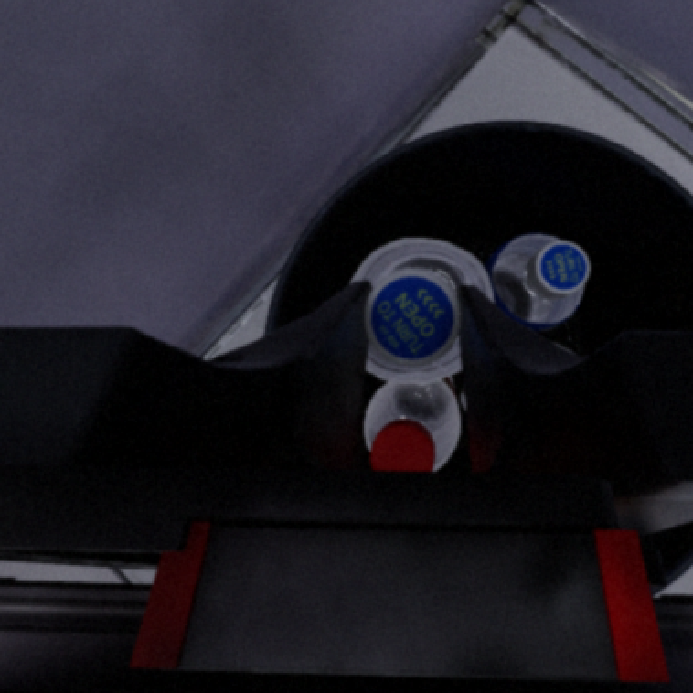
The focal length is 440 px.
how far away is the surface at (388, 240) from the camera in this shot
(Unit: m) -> In camera coordinates, the surface at (388, 240) has a depth of 0.332 m.
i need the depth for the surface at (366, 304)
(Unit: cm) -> The estimated depth of the surface at (366, 304) from the camera is 13.2 cm.
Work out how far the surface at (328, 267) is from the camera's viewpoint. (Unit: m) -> From the lens, the surface at (328, 267) is about 0.265 m away.
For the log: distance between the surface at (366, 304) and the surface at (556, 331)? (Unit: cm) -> A string stretched from the surface at (366, 304) to the surface at (556, 331) would measure 34.4 cm.
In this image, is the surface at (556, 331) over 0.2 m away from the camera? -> yes
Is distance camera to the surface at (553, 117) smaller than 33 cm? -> no
